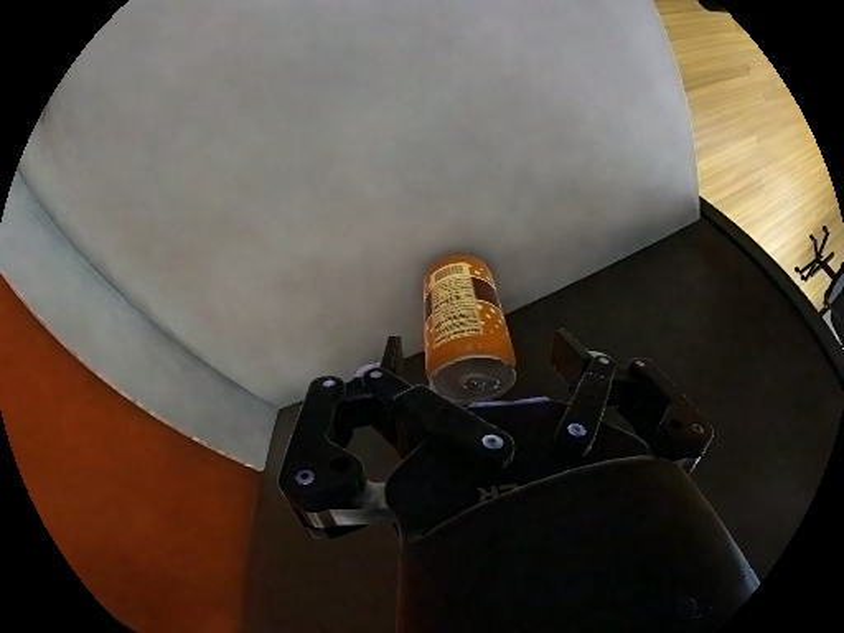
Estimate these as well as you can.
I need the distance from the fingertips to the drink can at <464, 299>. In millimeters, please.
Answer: 29
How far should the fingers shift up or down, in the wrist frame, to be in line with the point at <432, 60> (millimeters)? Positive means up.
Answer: +170
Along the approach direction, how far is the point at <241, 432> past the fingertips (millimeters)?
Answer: 104
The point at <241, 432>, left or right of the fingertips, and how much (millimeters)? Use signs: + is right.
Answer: -286
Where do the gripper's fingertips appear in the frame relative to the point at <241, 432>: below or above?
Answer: above
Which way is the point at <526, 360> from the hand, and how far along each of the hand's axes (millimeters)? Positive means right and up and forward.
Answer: (+54, -43, +49)
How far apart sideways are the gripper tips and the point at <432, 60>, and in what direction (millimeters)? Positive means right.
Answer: -26
